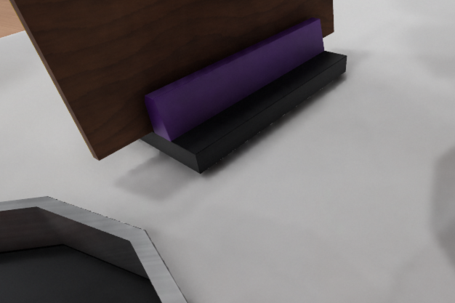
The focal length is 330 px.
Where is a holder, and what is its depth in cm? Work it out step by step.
Position in the image: (184, 133)
Opposite edges: (218, 61), (265, 128)
Apparent span = √((265 − 218)² + (128 − 61)²) = 82 px
Physical span ≈ 2.7 cm
Distance from the camera = focal length × physical span / apparent span = 330 × 2.7 / 82 = 10.9 cm
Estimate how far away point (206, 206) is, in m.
0.088
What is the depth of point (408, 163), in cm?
9.7
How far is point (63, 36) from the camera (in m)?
0.077
